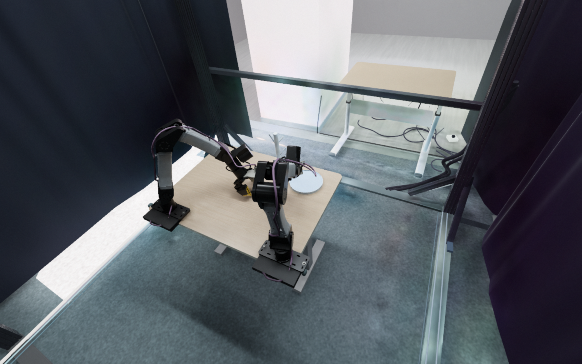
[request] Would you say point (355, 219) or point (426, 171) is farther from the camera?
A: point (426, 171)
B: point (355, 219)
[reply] A
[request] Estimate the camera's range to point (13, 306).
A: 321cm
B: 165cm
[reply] B
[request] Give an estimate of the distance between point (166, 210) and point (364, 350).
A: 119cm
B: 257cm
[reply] A
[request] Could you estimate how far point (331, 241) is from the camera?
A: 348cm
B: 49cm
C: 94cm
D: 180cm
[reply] D
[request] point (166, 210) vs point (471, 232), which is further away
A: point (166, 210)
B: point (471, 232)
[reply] B
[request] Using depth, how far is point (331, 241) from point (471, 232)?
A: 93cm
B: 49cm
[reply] A
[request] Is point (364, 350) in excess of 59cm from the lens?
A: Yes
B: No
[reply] A
